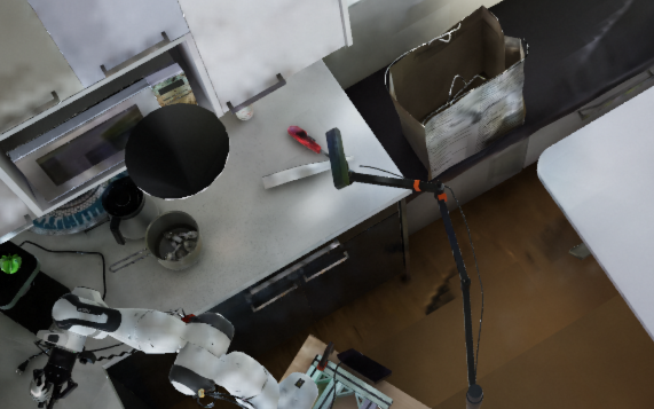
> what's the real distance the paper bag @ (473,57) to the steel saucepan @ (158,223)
~1.3 metres
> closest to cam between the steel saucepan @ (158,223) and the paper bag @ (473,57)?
the steel saucepan
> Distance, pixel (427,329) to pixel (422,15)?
~1.2 metres
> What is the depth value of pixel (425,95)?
~3.6 metres
